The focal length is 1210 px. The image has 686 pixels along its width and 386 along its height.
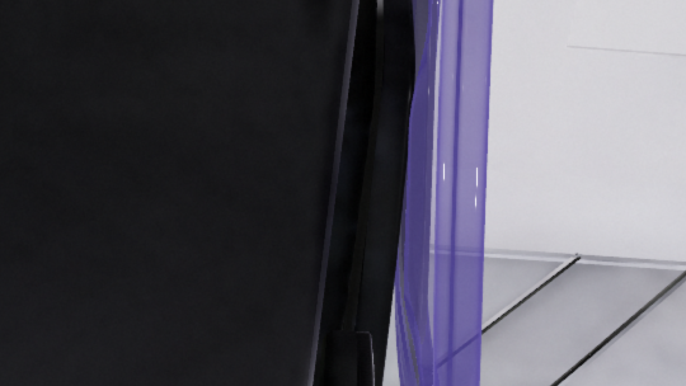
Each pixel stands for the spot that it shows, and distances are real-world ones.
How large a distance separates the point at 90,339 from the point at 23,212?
0.035 m

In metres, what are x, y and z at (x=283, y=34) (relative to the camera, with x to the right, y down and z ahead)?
(-0.009, -0.024, 0.185)

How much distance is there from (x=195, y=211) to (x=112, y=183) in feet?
0.050

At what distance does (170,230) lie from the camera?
0.214 m

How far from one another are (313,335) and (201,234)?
35 millimetres

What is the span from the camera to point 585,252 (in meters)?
0.660

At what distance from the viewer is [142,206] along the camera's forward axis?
210 millimetres

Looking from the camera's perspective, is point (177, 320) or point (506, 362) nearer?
point (177, 320)

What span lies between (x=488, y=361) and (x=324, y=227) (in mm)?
397

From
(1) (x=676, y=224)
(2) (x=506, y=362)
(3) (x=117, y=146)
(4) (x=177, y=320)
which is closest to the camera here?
(3) (x=117, y=146)

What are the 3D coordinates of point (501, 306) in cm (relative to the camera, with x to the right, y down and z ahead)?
(8.1, 5.9, 62.6)

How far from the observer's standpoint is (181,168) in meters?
0.204

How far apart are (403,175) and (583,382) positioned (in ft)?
1.141

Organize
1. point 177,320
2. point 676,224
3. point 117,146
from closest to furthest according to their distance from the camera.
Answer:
point 117,146, point 177,320, point 676,224

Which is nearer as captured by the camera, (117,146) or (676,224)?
(117,146)

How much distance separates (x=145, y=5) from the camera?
0.181 meters

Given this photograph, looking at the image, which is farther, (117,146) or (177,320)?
(177,320)

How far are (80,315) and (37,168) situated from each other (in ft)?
0.125

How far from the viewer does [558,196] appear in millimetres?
633

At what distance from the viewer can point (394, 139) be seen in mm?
272

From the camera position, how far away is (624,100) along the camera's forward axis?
1.870ft

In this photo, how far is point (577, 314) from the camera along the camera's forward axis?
2.059 ft

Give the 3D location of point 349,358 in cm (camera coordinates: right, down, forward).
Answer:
(0.1, 2.1, 15.6)
